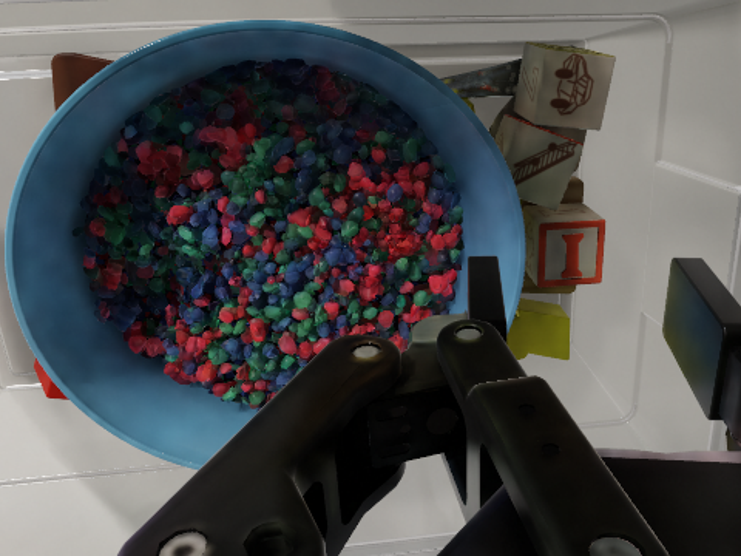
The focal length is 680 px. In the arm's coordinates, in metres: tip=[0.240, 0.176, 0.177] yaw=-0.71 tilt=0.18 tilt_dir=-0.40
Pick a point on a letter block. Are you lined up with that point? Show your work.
Letter block: at (562, 96)
Where the gripper would land: (501, 202)
Error right in the image ≈ 0.032 m
Error up in the image ≈ 0.033 m
Image right, in the arm's axes = (cos(yaw), sin(yaw)) = (cos(-0.71), sin(-0.71)) = (0.758, -0.652)
Image up, in the arm's axes = (-sin(yaw), cos(yaw)) = (0.652, 0.758)
Move = error right × image right + error up × image up = 0.032 × (0.758, -0.652) + 0.033 × (0.652, 0.758) = (0.046, 0.004) m
Goal = tip + move = (0.240, 0.176) + (0.046, 0.004) = (0.286, 0.180) m
Distance to move = √(0.046² + 0.004²) = 0.046 m
Lined up (within 0.02 m)? 0.046 ≥ 0.02, so no
